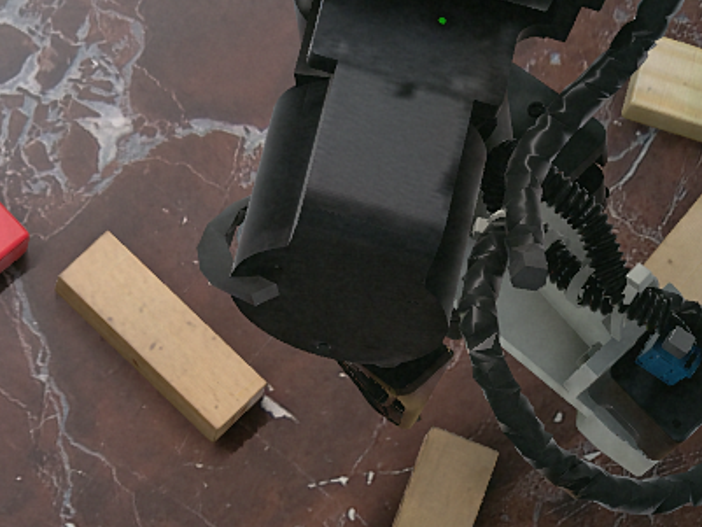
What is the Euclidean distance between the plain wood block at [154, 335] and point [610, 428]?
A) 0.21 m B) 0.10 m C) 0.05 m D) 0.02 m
A) 0.21 m
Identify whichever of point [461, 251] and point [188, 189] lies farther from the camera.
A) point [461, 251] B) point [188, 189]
B) point [188, 189]
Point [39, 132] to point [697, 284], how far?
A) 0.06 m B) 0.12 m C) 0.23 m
C) 0.23 m
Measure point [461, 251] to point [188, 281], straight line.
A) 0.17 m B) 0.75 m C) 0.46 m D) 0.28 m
D) 0.28 m
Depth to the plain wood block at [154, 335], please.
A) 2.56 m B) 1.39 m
B) 1.39 m
